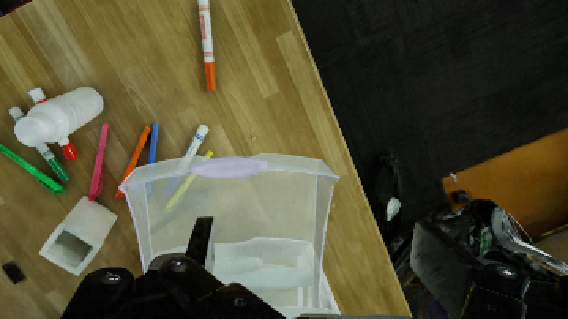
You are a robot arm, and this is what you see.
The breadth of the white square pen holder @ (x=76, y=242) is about 67 mm.
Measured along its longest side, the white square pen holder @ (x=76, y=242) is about 110 mm.
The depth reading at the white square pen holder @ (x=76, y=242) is 601 mm.
